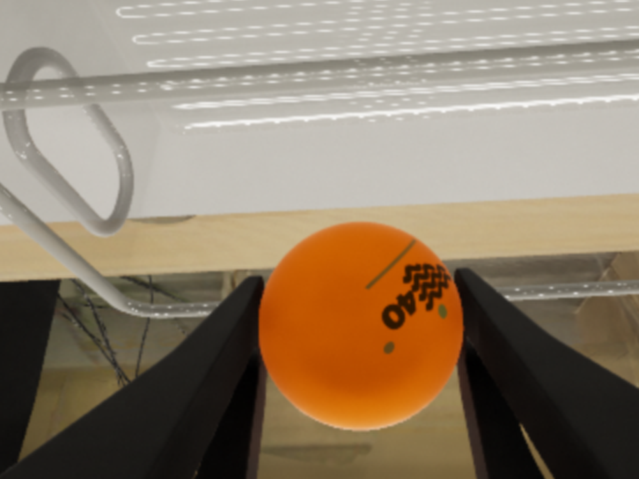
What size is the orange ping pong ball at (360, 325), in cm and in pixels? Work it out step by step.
True size ≈ 3.7 cm
Edges: (360, 222), (360, 429)
Size in pixels = 429 - 222 = 207 px
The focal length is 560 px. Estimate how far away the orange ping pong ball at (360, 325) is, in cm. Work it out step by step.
Distance from the camera = focal length · true size / size in pixels = 560 · 3.7 / 207 = 10.0 cm
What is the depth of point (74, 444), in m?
0.059
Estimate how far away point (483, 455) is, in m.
0.097
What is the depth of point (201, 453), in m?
0.070
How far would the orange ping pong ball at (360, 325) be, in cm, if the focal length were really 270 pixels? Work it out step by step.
Distance from the camera = focal length · true size / size in pixels = 270 · 3.7 / 207 = 4.8 cm
